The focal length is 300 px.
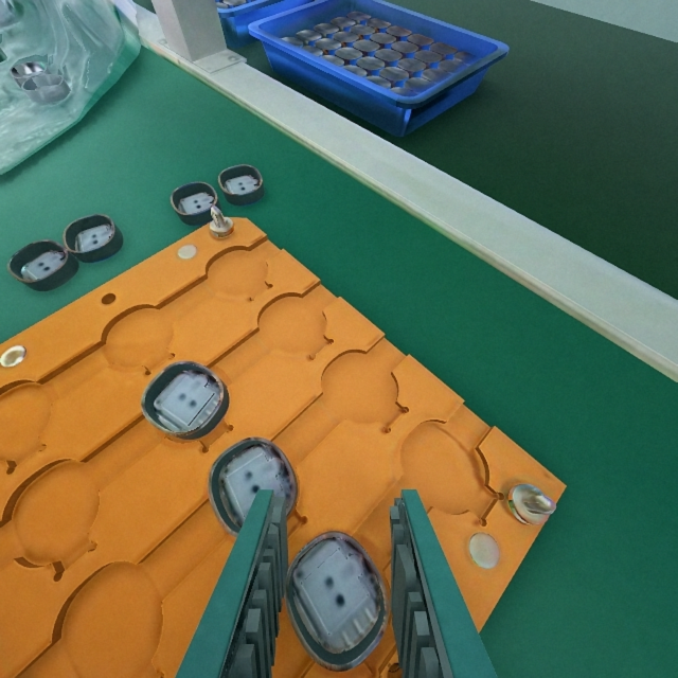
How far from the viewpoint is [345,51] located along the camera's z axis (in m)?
0.315

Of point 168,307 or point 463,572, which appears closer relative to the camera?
point 463,572

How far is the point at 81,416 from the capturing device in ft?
0.356

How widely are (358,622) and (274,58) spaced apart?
18.19 inches

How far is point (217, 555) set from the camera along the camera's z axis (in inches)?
3.54

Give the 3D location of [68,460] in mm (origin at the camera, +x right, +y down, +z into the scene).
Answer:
(-95, 43, 105)

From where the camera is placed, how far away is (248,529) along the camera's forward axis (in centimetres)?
6.6

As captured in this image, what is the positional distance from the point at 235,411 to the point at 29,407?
8.0cm

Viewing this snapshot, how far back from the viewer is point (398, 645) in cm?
6.2

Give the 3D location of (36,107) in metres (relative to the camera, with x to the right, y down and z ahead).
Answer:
(-0.226, -0.173, 0.222)

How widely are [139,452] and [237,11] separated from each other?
1.545 feet

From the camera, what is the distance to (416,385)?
4.54 inches

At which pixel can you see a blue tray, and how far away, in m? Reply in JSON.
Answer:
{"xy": [393, 116], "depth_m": 0.268}

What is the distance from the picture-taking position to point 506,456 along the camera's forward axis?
10.4 centimetres

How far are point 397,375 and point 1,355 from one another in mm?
159

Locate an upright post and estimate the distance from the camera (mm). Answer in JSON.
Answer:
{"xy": [199, 36], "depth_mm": 244}

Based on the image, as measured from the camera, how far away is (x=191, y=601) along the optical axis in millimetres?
85

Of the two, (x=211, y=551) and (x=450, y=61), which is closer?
(x=211, y=551)

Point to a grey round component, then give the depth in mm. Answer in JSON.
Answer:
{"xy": [335, 590], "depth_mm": 85}

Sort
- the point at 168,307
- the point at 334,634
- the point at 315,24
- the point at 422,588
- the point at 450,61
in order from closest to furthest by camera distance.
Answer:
the point at 422,588 < the point at 334,634 < the point at 168,307 < the point at 450,61 < the point at 315,24
